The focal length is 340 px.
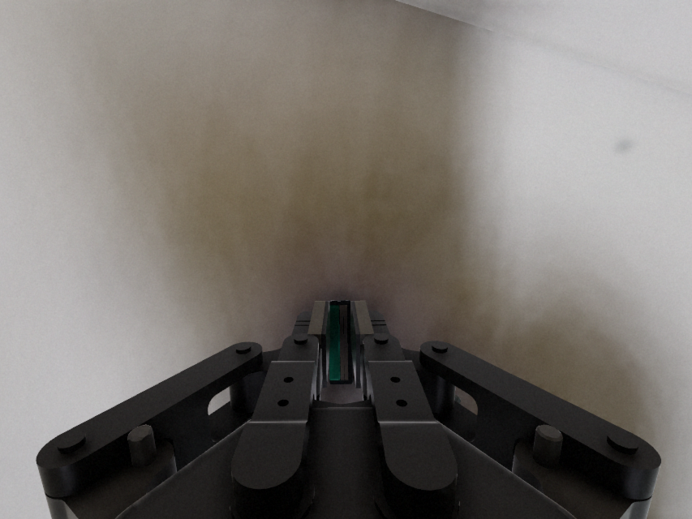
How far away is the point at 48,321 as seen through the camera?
17.8cm

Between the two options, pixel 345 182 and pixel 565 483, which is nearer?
pixel 565 483

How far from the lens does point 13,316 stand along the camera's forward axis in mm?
178

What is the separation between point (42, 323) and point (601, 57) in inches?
13.20

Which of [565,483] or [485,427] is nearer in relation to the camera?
[565,483]

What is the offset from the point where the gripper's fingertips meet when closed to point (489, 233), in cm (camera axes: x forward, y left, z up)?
(3.2, -7.9, 4.4)

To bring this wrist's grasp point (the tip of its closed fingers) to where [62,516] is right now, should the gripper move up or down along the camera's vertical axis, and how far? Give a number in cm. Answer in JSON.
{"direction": "down", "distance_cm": 2.2}

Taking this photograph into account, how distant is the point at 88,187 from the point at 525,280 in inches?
9.60

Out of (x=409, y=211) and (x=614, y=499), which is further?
(x=409, y=211)

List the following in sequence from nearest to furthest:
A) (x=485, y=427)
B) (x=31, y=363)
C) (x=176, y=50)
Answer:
(x=485, y=427) → (x=31, y=363) → (x=176, y=50)

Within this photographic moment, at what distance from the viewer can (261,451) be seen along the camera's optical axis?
6.0 cm

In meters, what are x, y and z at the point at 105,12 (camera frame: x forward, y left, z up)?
(0.199, 0.143, 0.147)

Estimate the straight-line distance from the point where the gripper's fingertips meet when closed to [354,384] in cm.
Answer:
4.1

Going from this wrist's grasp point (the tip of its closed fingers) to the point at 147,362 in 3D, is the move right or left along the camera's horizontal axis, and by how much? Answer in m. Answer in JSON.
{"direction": "left", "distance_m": 0.102}

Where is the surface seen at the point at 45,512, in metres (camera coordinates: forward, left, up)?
(0.168, 0.153, -0.129)

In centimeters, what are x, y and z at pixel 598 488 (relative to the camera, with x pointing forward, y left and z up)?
(7.2, -5.1, -4.6)

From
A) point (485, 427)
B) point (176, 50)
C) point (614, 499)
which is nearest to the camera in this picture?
point (614, 499)

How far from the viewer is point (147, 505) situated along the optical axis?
59 mm

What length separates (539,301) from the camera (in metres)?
0.183

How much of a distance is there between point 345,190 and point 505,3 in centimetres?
12.7

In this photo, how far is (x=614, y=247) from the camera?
187mm

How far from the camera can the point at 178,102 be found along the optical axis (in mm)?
193

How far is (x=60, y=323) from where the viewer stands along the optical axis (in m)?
0.178

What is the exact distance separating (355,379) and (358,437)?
0.053m

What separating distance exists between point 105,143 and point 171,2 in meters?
0.094

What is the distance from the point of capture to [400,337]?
7.10 inches

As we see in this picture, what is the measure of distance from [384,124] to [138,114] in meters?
0.141
